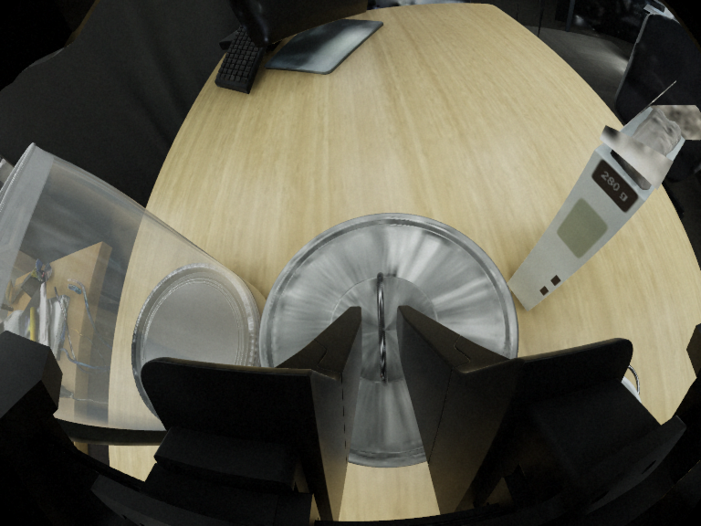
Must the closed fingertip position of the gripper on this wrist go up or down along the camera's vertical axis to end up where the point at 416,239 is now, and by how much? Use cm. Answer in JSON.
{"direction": "up", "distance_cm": 3.3}

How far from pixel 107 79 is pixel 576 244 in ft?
4.395

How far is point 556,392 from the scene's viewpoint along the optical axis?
3.5cm

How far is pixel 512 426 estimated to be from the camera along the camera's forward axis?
0.121 feet

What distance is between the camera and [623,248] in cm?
20.5

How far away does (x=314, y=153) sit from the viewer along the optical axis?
0.332 metres

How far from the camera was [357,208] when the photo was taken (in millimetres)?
285

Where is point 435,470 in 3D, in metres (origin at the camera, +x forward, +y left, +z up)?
(0.061, -0.023, -0.055)

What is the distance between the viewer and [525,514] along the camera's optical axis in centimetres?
2.1

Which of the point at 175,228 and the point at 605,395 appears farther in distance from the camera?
the point at 175,228

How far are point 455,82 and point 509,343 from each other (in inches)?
15.43

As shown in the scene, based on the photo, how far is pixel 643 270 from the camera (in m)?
0.190

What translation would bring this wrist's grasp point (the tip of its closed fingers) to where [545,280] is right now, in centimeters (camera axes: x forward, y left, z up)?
(5.8, -12.1, 0.9)

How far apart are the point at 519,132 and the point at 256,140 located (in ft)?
1.145

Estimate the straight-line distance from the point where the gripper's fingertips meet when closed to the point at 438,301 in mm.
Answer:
29

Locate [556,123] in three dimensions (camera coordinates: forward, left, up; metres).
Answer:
(0.286, -0.271, 0.184)

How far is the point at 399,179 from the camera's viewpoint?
29.0 centimetres

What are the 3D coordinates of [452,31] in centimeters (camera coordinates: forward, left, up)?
(43.3, -20.6, 46.8)

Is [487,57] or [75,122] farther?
[75,122]

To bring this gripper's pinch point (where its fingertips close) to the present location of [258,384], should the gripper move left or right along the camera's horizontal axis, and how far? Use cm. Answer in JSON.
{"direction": "left", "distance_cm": 2.3}

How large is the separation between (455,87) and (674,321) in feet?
1.333

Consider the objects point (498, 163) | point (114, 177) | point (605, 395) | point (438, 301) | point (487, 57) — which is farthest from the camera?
point (114, 177)

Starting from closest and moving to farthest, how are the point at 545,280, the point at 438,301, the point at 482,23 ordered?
the point at 438,301
the point at 545,280
the point at 482,23

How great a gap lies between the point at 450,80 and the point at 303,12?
243 mm

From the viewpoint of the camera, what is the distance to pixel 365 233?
0.481 ft

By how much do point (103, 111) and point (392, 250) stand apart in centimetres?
136.2

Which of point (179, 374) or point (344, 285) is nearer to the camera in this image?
point (179, 374)
